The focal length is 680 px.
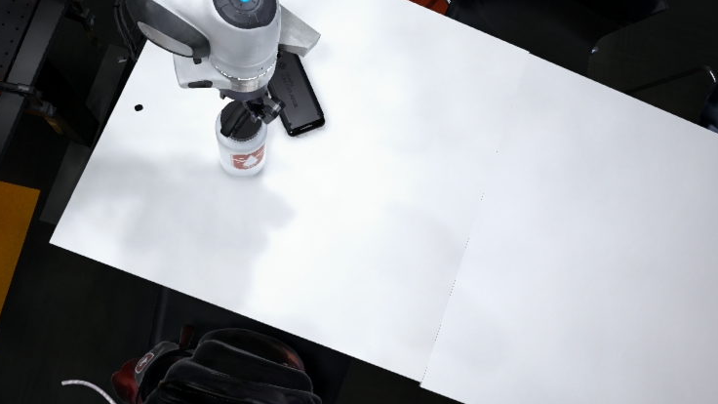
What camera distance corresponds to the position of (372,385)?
6.701 ft

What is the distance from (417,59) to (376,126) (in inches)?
7.15

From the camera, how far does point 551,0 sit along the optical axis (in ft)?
5.802

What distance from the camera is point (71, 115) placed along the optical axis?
1.742 meters

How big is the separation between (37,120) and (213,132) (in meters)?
0.942

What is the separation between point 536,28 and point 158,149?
106.1 cm

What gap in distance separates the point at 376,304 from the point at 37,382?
3.661ft

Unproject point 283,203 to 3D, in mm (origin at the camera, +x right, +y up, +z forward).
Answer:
(-152, -3, 1371)

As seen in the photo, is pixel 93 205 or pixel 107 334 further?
pixel 107 334

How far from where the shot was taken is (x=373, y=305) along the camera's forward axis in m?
1.358

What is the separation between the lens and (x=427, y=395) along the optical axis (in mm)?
2063

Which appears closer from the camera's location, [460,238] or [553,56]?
[460,238]

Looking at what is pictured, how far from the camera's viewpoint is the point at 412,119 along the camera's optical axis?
1.450 meters

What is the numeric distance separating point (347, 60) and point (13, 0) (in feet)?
2.129

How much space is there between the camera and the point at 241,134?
1.140m

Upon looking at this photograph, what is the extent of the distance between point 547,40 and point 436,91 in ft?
1.763

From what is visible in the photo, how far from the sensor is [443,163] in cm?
144.2

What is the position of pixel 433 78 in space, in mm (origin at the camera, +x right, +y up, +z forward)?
(162, 267, 1477)

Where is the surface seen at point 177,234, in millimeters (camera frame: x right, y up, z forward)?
(-353, -63, 1326)

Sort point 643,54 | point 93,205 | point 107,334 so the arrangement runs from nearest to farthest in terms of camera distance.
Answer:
point 93,205, point 107,334, point 643,54

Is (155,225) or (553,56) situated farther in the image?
(553,56)

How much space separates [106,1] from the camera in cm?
213.9

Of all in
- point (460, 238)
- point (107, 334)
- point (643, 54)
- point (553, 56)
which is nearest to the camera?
point (460, 238)
